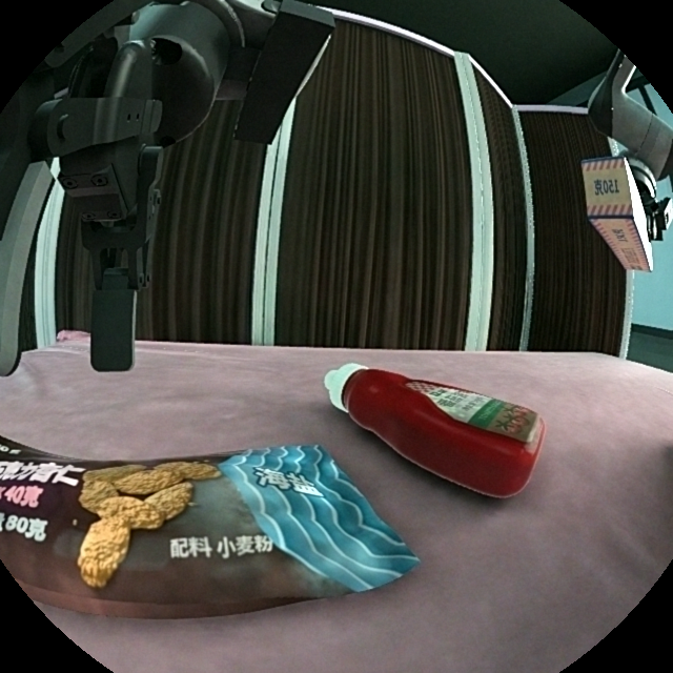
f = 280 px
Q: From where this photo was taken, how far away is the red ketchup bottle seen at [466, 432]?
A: 12.2cm
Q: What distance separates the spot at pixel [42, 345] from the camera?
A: 56.1cm
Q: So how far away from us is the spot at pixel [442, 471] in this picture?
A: 12.6cm
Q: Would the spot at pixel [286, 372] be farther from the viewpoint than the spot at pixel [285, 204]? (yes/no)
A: no
